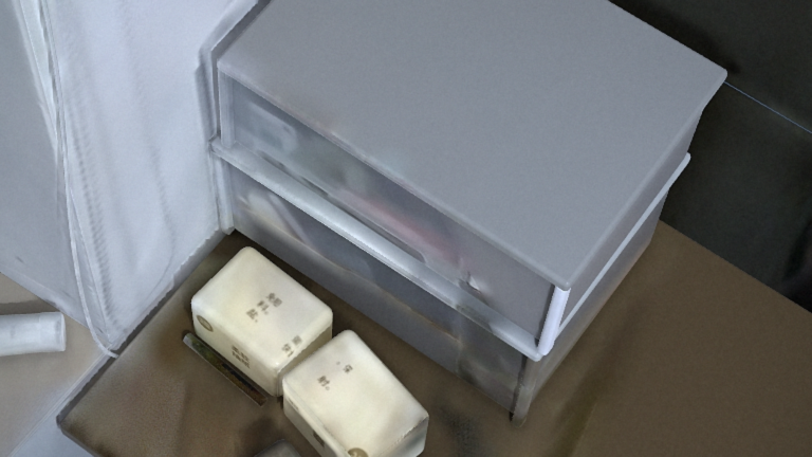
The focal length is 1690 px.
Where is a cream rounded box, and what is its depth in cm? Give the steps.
Position in the image: (266, 329)
Edges: (228, 360), (293, 279)
Apparent span = sqrt((293 - 228)**2 + (360 - 279)**2) = 104 px
True span ~ 11.6 cm
Distance from the camera = focal length * true span / apparent span = 1690 * 11.6 / 104 = 188.5 cm
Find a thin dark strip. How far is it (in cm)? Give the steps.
Position in the image: (232, 375)
Edges: (185, 335), (265, 403)
Apparent span = sqrt((265 - 185)**2 + (403 - 335)**2) = 105 px
True span ~ 11.8 cm
Distance from the camera = focal length * true span / apparent span = 1690 * 11.8 / 105 = 189.9 cm
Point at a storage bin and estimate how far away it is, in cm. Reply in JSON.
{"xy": [446, 125], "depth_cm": 159.5}
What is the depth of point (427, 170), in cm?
157.0
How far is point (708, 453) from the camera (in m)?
1.819
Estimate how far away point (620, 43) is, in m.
1.650
